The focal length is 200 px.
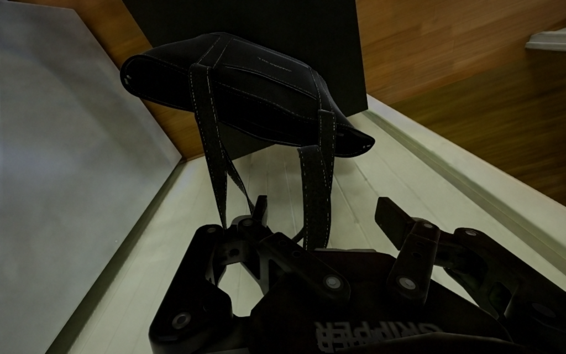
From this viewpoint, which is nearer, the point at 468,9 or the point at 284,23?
the point at 284,23

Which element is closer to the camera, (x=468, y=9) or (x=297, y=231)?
(x=297, y=231)

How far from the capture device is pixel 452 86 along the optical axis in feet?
3.612

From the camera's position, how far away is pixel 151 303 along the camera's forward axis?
1.744 feet

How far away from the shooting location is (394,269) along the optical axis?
2.92 inches

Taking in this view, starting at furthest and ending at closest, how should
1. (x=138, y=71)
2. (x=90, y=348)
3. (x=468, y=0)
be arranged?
(x=468, y=0), (x=90, y=348), (x=138, y=71)

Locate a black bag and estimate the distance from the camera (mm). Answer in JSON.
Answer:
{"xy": [225, 67], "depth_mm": 371}

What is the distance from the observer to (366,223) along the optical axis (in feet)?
1.661

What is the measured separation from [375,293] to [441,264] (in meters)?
0.064

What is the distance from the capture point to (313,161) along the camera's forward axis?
257 millimetres

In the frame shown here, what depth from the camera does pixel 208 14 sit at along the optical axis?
0.515 metres

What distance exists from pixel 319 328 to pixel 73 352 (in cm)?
79.6

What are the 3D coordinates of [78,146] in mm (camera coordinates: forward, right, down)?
(652, -674, -101)

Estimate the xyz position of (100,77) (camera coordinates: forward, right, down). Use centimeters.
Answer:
(80.8, -74.8, -40.8)

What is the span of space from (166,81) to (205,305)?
0.481 m

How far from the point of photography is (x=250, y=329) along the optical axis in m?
0.062

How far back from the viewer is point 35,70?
1.963 ft

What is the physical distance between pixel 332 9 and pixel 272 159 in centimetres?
56.5
